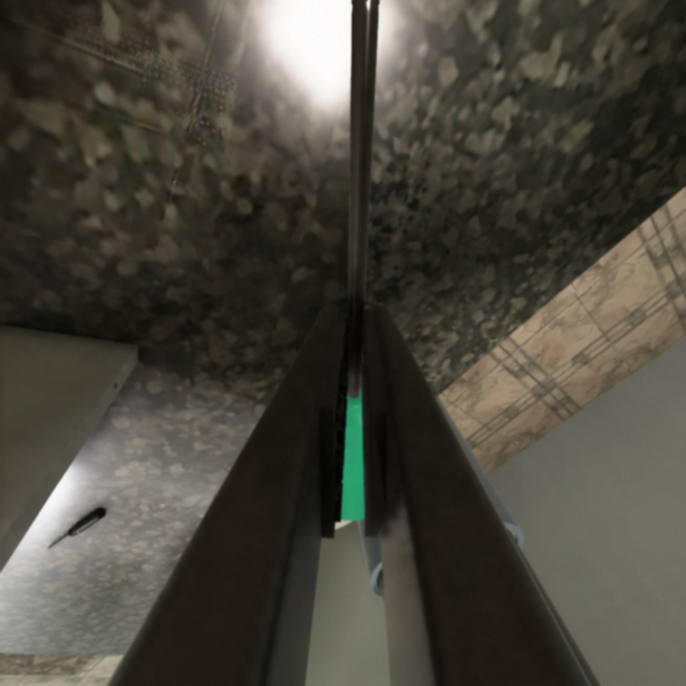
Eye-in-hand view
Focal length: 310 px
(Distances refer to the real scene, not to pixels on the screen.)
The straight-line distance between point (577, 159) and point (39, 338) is 301mm.
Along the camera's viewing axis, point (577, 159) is 168mm out.
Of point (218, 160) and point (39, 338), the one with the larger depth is point (39, 338).
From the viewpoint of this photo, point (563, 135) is 160mm away.
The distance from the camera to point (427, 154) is 155mm.
